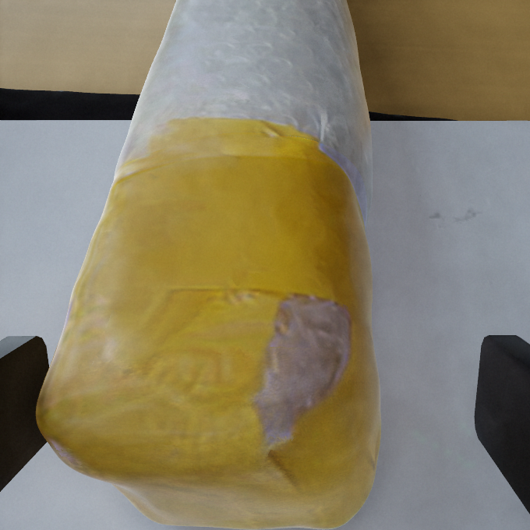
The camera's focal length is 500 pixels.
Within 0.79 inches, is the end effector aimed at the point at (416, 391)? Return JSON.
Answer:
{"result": false}
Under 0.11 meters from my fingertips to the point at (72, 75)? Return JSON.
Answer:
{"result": false}
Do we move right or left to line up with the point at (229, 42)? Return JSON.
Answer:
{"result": "left"}
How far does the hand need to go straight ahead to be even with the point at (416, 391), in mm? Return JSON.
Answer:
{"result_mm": 31}
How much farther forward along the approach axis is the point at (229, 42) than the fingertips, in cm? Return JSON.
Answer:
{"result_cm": 5.4}
